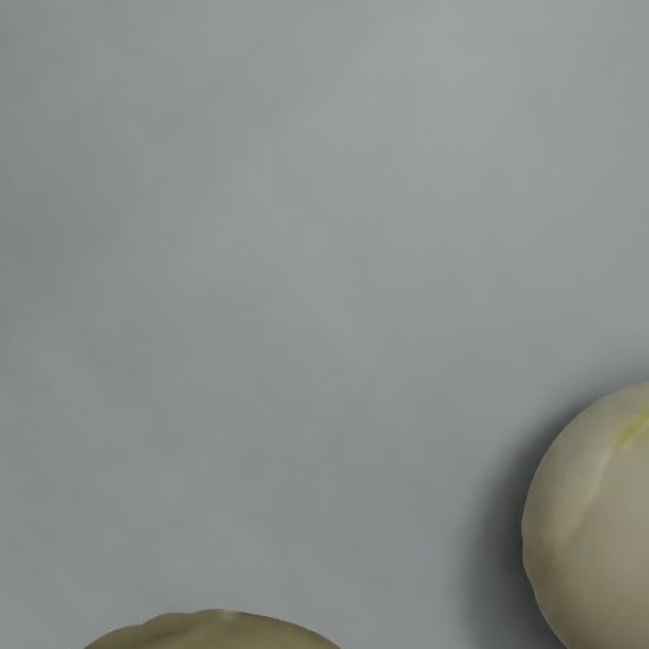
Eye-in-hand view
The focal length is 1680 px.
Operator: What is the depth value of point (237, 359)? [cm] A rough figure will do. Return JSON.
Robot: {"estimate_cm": 29}
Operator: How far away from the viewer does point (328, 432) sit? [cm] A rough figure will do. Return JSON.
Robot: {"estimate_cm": 29}
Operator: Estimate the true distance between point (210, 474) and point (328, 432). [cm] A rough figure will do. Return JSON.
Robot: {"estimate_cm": 2}
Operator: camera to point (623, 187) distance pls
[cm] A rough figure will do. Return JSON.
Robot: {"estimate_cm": 30}
